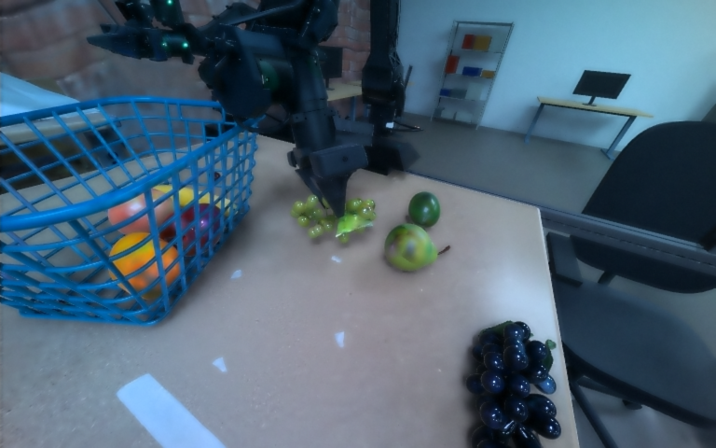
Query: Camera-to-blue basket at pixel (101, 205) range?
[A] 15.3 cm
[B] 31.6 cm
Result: [A] 15.3 cm
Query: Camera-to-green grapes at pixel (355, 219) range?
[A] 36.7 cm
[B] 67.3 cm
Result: [A] 36.7 cm
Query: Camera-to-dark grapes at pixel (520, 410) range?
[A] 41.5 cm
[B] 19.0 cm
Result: [B] 19.0 cm
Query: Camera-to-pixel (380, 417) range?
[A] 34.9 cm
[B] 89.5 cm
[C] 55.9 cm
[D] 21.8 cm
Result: [D] 21.8 cm
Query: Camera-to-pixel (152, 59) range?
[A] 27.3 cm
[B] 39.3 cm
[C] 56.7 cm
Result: [C] 56.7 cm
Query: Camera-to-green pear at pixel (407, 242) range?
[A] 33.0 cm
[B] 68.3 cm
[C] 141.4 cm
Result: [A] 33.0 cm
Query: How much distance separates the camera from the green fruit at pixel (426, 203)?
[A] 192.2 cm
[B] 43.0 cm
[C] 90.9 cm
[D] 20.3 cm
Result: [B] 43.0 cm
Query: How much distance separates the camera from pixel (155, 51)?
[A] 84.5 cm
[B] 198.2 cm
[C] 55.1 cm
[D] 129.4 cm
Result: [C] 55.1 cm
